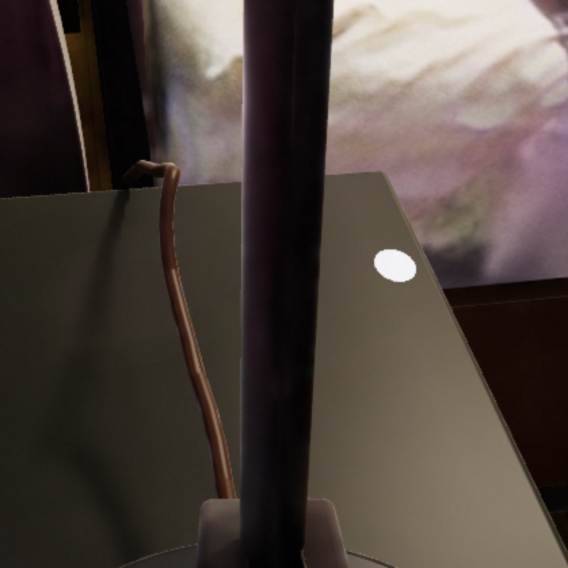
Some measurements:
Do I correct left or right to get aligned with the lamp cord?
Left
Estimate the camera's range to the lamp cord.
Approx. 0.351 metres
